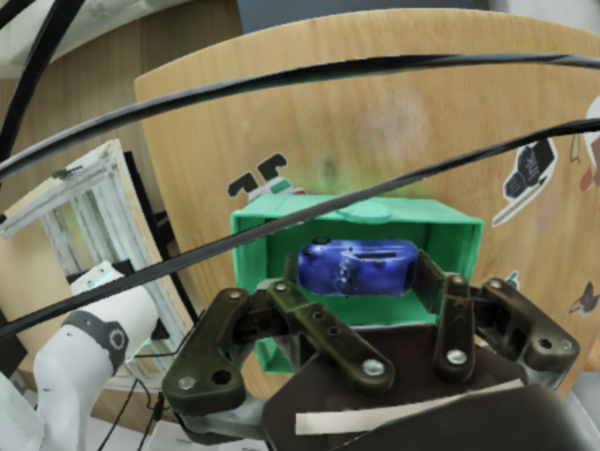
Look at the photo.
The surface at (232, 186) lies at roughly 20.4 centimetres from the camera.
The straight-line distance between the surface at (241, 306) and the surface at (232, 186) is 11.9 centimetres.
Measured point to point, the surface at (466, 383) and the surface at (32, 140) are 204.9 centimetres apart.
The distance from the surface at (355, 313) to the surface at (304, 413) is 12.8 centimetres.
Comparing how far the surface at (32, 140) and the surface at (355, 313) are from the camera, the farther is the surface at (32, 140).
Between the surface at (241, 306) and the surface at (466, 383), the one closer to the camera is the surface at (466, 383).
